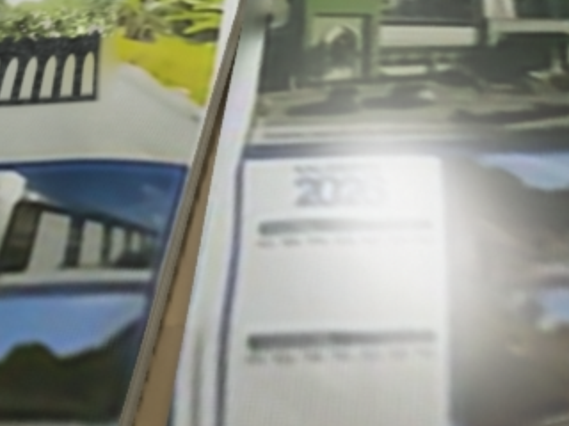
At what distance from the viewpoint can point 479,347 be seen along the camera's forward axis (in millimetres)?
934

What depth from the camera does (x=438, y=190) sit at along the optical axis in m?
1.034

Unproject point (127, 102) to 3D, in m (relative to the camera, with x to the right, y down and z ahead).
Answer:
(-0.158, -0.113, 1.132)

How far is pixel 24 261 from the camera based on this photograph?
1033 mm

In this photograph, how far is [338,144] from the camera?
108.1 centimetres

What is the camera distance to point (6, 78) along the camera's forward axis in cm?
117.6

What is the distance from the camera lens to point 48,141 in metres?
1.117

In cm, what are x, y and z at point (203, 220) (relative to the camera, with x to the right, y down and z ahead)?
(-7.6, 0.6, 107.8)

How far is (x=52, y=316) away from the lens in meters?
0.993

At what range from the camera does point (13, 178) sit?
1096 millimetres

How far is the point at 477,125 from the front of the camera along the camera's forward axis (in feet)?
3.522

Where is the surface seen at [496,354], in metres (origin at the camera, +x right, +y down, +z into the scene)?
(0.176, 0.116, 0.928)
